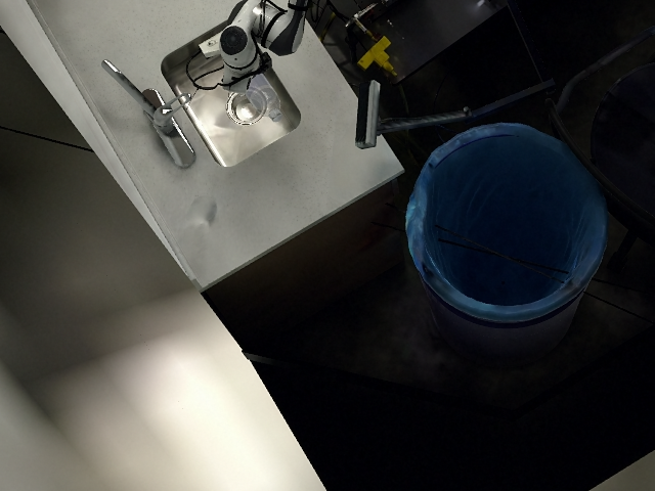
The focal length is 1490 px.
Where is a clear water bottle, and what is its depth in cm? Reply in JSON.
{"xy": [256, 94], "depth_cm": 386.4}
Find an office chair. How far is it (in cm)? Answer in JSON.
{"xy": [631, 144], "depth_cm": 430.8}
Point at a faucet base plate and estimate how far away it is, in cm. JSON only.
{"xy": [176, 148], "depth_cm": 400.3}
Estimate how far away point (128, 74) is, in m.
4.09
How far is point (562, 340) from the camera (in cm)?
464.6
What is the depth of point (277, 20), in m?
3.65
